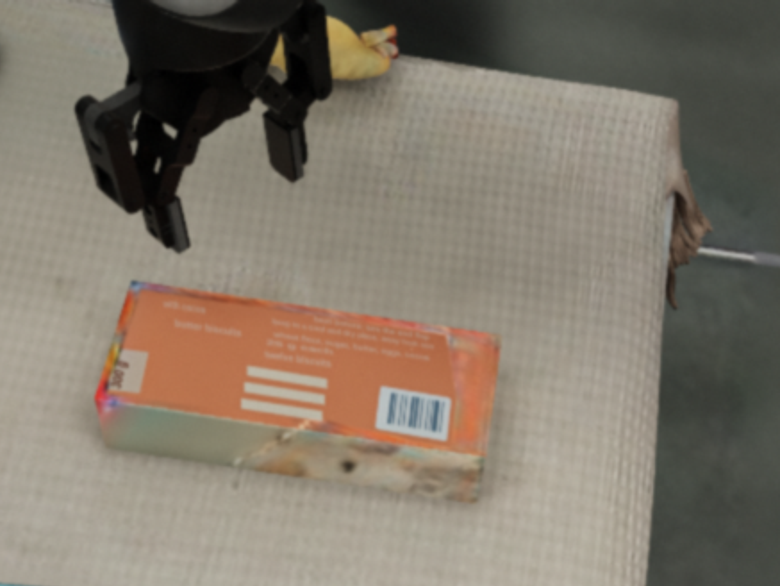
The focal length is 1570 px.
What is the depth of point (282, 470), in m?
0.914
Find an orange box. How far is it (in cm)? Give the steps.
Pixel: (327, 429)
Edges: (105, 361), (490, 419)
Apparent size = √((490 − 105)² + (419 − 361)²) = 389 px
Actual size ≈ 22.0 cm
Depth = focal length × actual size ÷ apparent size = 1570 × 22.0 ÷ 389 = 88.8 cm
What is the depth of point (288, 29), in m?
0.797
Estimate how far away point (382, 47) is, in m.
1.066
